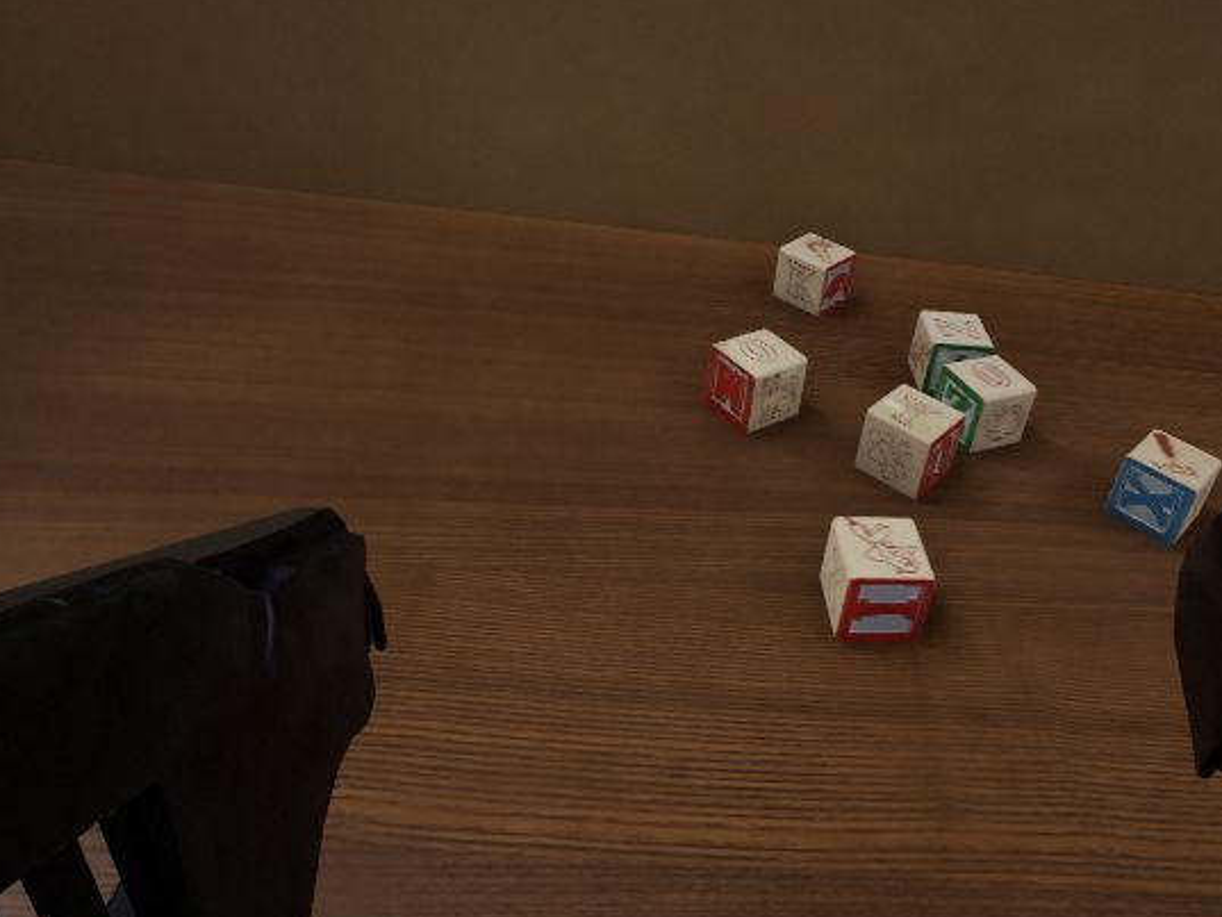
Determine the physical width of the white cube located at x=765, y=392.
1.6 inches

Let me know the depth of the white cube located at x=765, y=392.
16.5 inches

